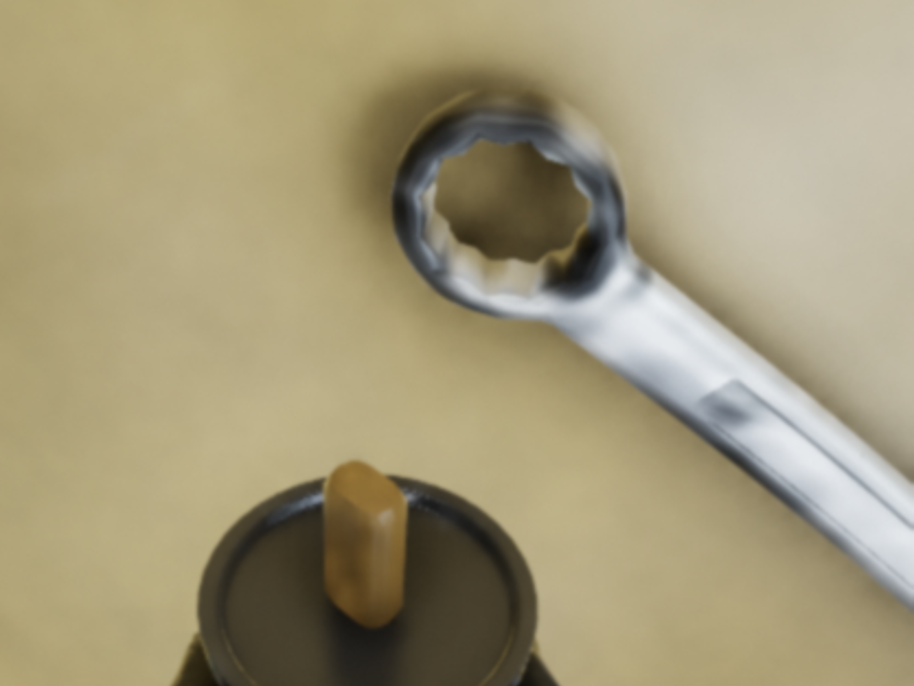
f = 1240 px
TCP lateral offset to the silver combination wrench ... Right: 2 inches
